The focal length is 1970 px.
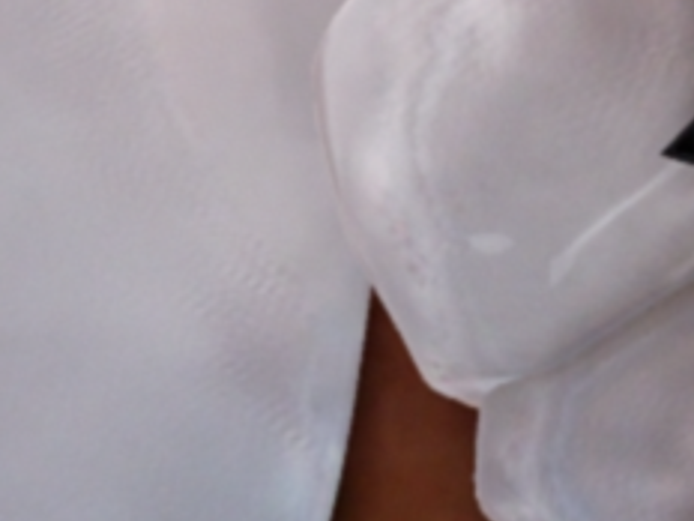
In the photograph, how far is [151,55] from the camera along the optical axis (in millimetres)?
509

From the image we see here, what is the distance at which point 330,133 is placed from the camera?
393mm

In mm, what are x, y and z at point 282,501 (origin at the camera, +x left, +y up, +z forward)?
(13, -51, 423)

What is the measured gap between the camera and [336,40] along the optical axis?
394mm

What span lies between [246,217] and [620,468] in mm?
131

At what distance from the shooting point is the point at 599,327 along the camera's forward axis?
0.39 meters

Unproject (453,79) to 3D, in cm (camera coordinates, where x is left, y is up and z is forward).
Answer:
(-2.0, 3.4, 37.1)

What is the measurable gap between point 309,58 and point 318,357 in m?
0.09

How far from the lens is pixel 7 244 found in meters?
0.48

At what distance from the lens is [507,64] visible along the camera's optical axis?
37.0cm

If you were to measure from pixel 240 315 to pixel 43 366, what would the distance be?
0.152 feet

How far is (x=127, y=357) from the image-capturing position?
45.7 cm

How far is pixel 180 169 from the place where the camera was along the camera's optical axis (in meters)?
0.49

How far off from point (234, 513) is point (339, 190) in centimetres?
7.8

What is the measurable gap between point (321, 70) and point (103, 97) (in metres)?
0.12

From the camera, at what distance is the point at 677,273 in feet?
1.27

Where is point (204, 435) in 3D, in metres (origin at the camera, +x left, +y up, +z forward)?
(0.031, -0.038, 0.439)
